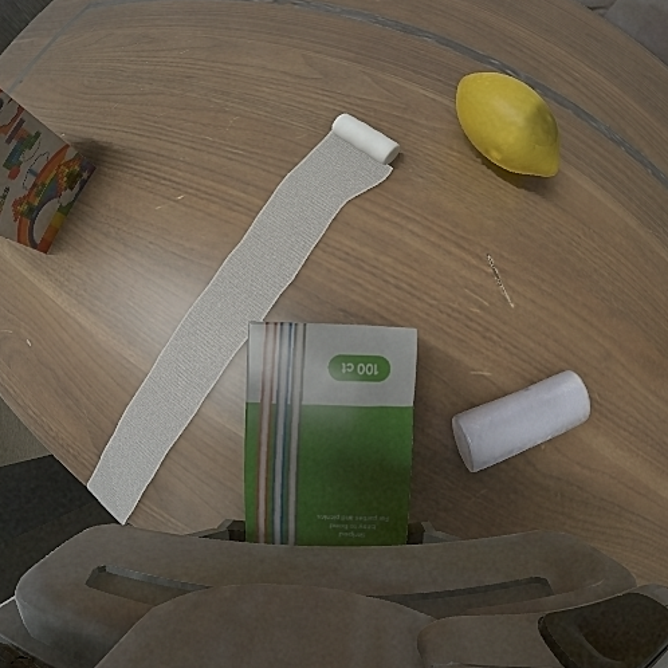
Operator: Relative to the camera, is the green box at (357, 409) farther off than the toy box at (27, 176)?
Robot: No.
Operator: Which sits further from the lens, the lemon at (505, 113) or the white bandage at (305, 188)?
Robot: The white bandage.
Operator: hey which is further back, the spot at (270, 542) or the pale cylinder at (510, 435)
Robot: The pale cylinder at (510, 435).
